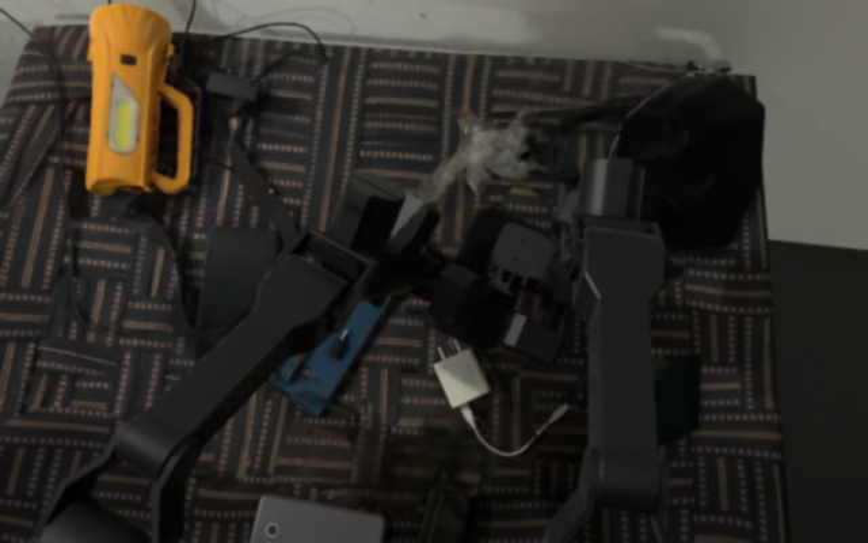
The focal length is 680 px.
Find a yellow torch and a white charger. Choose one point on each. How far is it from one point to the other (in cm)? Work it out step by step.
Yellow torch: at (139, 60), depth ~ 82.2 cm
White charger: at (463, 378), depth ~ 77.8 cm
Difference across the image ~ 54.0 cm
Depth difference = 82.2 - 77.8 = 4.4 cm
Total distance = sqrt(difference across the image**2 + depth difference**2) = sqrt(54.0**2 + 4.4**2) = 54.2 cm
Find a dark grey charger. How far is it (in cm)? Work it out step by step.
Position in the image: (248, 94)
Edges: (207, 91), (261, 101)
Size in pixels = sqrt((261 - 207)**2 + (101 - 91)**2) = 55 px
Physical size ~ 6.7 cm
Distance from the camera = focal length * physical size / size in pixels = 680 * 6.7 / 55 = 82.8 cm
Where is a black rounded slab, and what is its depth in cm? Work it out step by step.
Position in the image: (235, 278)
Edges: (232, 324), (244, 228)
Size in pixels = sqrt((244 - 232)**2 + (324 - 228)**2) = 97 px
Physical size ~ 11.8 cm
Distance from the camera = focal length * physical size / size in pixels = 680 * 11.8 / 97 = 82.7 cm
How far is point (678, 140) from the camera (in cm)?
79.3
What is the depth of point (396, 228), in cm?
70.3
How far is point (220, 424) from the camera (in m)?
0.509
